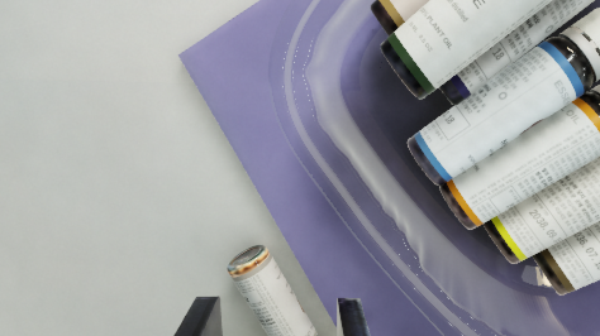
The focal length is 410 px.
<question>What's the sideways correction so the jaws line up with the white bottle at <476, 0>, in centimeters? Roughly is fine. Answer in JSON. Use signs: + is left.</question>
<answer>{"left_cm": -6}</answer>
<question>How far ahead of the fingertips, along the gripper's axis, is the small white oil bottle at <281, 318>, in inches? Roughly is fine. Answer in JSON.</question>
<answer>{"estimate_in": 3}</answer>
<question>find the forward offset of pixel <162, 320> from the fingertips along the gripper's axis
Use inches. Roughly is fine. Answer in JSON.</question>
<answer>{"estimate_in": 5}</answer>
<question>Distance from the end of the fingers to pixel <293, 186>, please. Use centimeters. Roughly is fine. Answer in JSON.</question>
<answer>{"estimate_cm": 9}</answer>
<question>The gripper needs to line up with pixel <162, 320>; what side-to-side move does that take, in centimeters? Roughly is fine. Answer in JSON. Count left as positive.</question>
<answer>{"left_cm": 8}</answer>
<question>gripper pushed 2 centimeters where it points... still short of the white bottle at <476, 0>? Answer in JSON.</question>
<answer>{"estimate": false}</answer>
